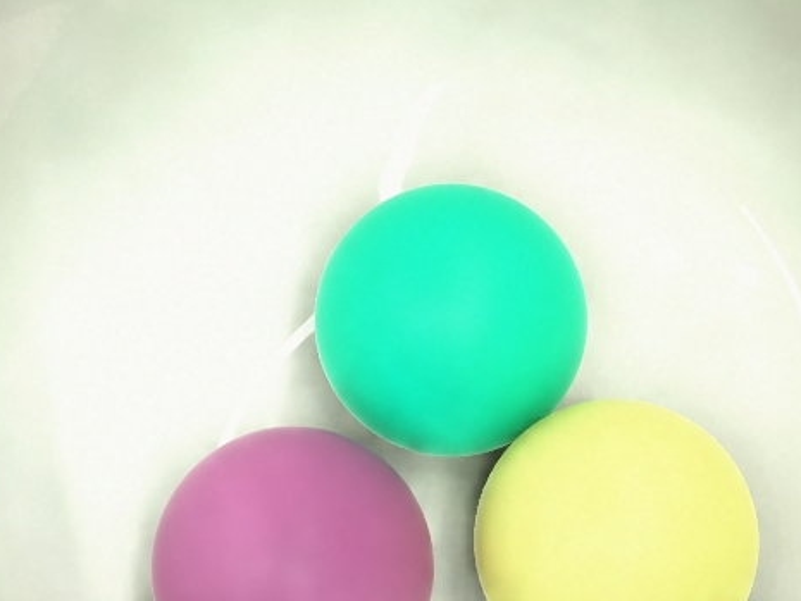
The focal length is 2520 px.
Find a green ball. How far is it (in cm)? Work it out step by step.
Position in the image: (486, 278)
Endpoints: (313, 319), (586, 319)
Size in the image = 586 - 313 = 273 px
Physical size ≈ 3.9 cm
Depth = focal length * physical size / size in the image = 2520 * 3.9 / 273 = 36.0 cm
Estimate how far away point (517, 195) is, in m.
0.391
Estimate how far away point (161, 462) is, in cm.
37.6
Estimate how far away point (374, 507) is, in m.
0.340
